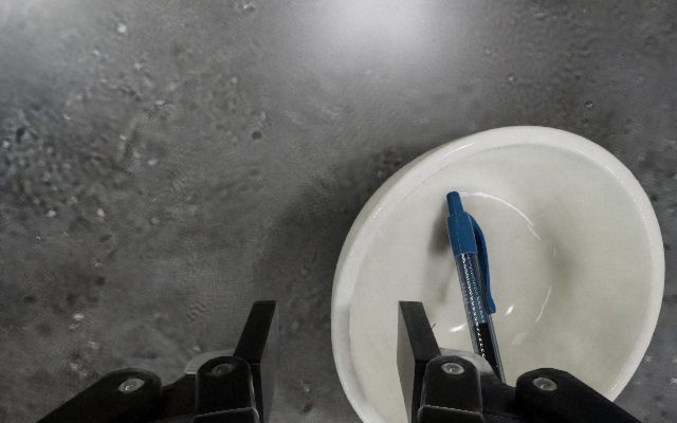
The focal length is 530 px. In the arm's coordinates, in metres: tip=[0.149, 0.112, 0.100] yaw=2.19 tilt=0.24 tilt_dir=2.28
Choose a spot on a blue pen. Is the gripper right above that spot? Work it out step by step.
Blue pen: pixel (478, 313)
Going straight down, the gripper lands at: (299, 257)
Offset right in the image ≈ 0.066 m
Offset up in the image ≈ -0.015 m
Image right, in the arm's axes = (cos(yaw), sin(yaw)) = (cos(2.19), sin(2.19)) = (-0.580, 0.814)
Image up, in the arm's axes = (-sin(yaw), cos(yaw)) = (-0.814, -0.580)
Move = offset right × image right + offset up × image up = 0.066 × (-0.580, 0.814) + (-0.015) × (-0.814, -0.580) = (-0.026, 0.062) m
New position = tip + move = (0.149, 0.112) + (-0.026, 0.062) = (0.123, 0.174) m
Distance to move = √((-0.026)² + 0.062²) = 0.067 m
Lined up (within 0.02 m)? 0.067 ≥ 0.02, so no
